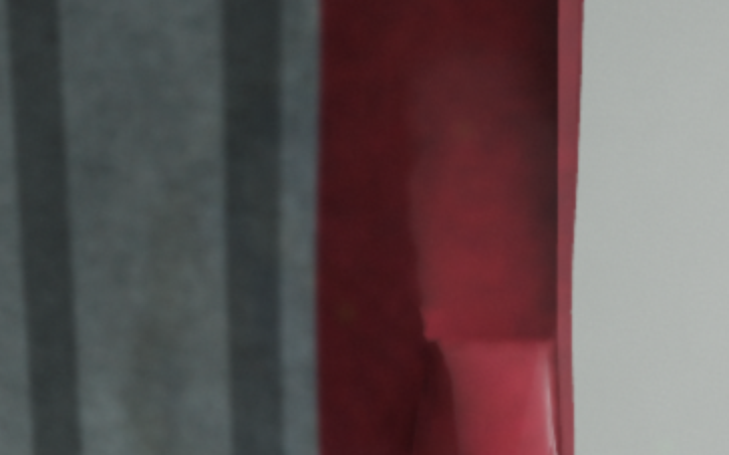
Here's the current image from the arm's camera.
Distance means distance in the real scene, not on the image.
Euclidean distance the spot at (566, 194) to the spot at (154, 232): 0.045 metres
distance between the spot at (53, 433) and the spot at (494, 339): 0.060 metres
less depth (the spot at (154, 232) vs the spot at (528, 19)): the spot at (528, 19)
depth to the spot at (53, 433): 0.157 metres
